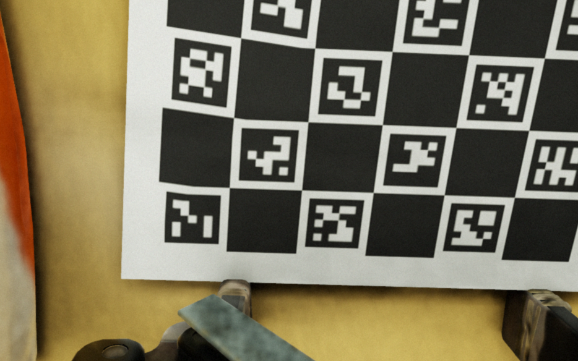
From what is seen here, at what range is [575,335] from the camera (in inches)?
4.59

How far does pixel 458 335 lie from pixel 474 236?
0.042m

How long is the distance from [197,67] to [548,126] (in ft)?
0.321

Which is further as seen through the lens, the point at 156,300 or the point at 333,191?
the point at 156,300

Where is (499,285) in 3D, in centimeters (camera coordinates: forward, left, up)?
(14.1, -6.4, -3.2)

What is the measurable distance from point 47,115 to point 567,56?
14.7 cm

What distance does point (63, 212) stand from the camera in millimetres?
146

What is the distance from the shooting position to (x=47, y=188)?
144 millimetres

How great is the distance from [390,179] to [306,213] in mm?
26

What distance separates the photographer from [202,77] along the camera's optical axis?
126mm

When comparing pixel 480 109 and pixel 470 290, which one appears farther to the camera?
pixel 470 290

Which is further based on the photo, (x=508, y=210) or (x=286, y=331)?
(x=286, y=331)

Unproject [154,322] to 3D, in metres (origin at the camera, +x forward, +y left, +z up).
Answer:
(0.156, 0.045, -0.048)

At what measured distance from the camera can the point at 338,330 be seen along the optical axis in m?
0.156

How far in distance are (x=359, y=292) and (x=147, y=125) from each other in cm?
8.5

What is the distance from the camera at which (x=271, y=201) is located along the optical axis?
0.134 m

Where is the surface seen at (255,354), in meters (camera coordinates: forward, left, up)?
(0.088, 0.006, -0.033)

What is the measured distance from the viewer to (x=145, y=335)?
0.157 m

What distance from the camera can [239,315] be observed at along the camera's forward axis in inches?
3.84

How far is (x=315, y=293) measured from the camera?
15.3 centimetres

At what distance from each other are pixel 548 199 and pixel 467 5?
60mm
